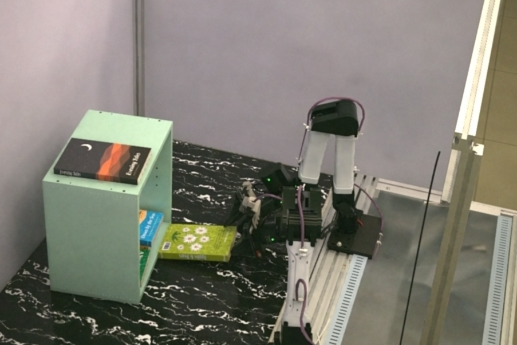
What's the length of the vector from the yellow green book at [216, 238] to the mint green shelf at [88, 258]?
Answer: 39 centimetres
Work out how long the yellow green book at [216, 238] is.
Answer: 20 centimetres
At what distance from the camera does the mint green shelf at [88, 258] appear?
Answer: 229 centimetres
